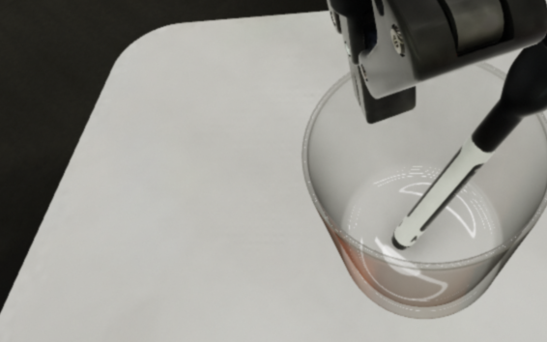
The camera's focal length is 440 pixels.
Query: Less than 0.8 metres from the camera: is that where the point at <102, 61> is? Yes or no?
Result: no
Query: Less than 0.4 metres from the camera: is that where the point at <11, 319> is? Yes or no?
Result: yes
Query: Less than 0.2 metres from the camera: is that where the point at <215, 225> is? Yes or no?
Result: no
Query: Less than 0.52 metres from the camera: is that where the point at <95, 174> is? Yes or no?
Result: yes
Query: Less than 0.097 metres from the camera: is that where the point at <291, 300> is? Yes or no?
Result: no
